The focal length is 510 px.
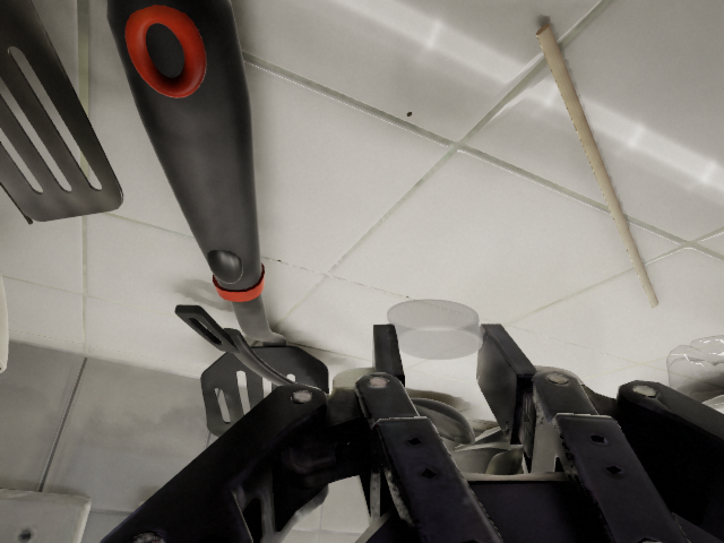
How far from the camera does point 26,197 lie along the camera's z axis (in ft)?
0.54

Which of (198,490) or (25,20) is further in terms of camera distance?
(25,20)

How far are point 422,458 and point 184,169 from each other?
0.350ft

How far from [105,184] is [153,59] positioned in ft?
0.16

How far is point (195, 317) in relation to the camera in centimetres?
27.6

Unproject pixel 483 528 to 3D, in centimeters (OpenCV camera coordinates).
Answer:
(1.7, 3.7, 7.4)

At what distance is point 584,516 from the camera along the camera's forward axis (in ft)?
0.27

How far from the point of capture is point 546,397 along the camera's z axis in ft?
0.38

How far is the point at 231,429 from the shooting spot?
4.15 inches

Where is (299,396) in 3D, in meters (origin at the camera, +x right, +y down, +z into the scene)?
(-0.014, 0.029, 0.118)

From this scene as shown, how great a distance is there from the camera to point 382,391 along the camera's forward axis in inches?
4.66

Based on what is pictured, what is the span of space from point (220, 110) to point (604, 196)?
0.425 feet

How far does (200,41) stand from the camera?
0.382 ft

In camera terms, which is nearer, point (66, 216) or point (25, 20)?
point (25, 20)

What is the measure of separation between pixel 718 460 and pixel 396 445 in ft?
0.22

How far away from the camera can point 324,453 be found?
11.9cm

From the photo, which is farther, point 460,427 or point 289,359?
point 460,427
